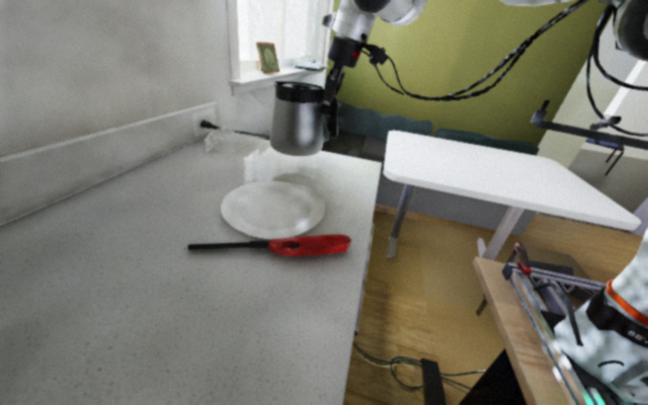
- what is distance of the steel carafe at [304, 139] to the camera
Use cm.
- 69.3 centimetres
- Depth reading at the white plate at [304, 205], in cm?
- 62.1 centimetres
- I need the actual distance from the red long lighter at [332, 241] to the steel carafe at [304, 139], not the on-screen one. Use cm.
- 33.1 centimetres
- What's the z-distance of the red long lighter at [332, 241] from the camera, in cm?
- 47.5 centimetres
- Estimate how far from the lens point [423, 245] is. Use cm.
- 202.9 centimetres
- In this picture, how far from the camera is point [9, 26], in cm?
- 43.3 centimetres
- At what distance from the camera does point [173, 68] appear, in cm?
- 77.1 centimetres
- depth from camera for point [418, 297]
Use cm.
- 159.0 centimetres
